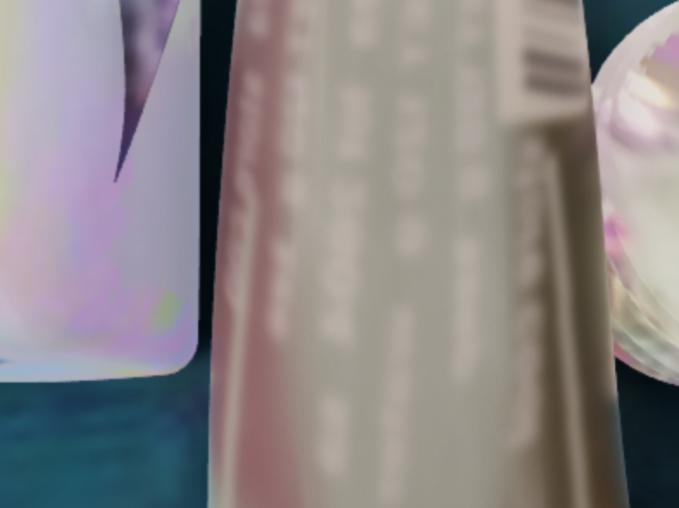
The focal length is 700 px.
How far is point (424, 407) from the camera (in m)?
0.082
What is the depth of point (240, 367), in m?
0.094
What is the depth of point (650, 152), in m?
0.100
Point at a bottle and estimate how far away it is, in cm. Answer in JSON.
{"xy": [447, 427], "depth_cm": 8.1}
